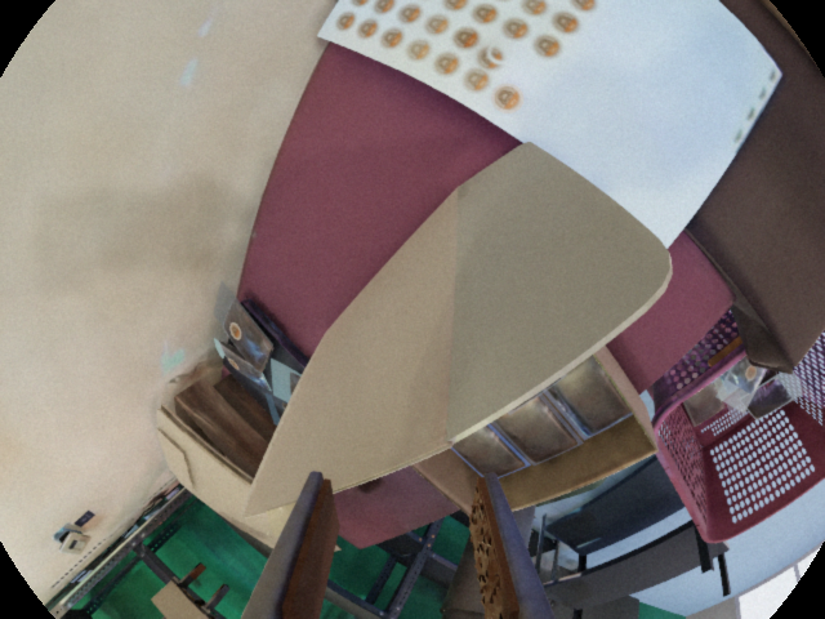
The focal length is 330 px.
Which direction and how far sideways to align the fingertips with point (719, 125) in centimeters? Close to 32.0 cm to the right.
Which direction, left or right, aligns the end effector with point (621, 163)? The answer is right.
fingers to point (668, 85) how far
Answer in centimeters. Estimated at 40.3 cm.
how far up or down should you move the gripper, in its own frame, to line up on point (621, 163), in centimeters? The gripper should go 16.8 cm up.
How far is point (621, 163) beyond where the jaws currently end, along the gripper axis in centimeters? 20.0 cm forward.
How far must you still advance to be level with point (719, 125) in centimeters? Point (719, 125) is 14.8 cm ahead.
